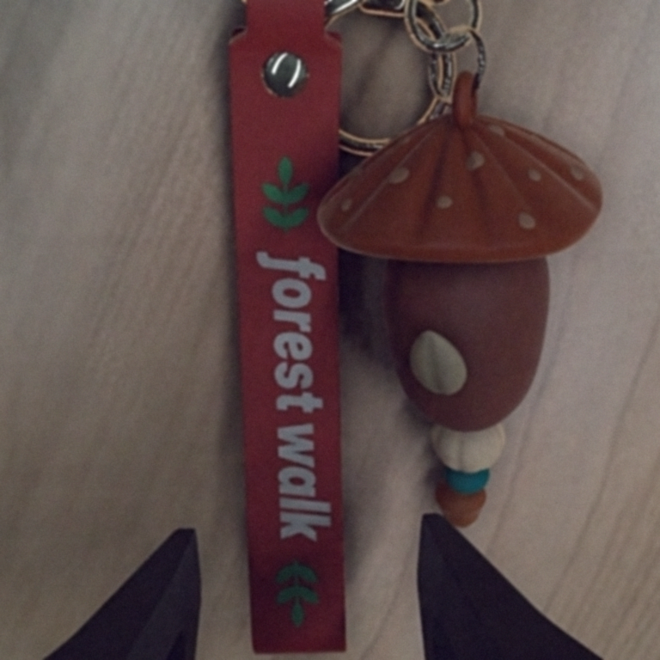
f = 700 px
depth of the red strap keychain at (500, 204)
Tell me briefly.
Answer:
Close to 7.7 centimetres.
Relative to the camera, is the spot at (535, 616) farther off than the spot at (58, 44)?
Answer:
no
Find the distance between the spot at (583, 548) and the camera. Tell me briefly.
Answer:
Somewhere near 13.0 centimetres.
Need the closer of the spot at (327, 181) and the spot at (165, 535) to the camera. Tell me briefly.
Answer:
That's the spot at (327, 181).
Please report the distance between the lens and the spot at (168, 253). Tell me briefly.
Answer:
It's 11.3 centimetres away.
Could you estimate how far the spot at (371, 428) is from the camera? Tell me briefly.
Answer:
12.2 centimetres.
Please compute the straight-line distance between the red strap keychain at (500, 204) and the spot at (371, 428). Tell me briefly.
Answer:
About 5.6 centimetres apart.
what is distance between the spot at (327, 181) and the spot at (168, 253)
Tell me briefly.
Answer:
Roughly 2.9 centimetres in a straight line.
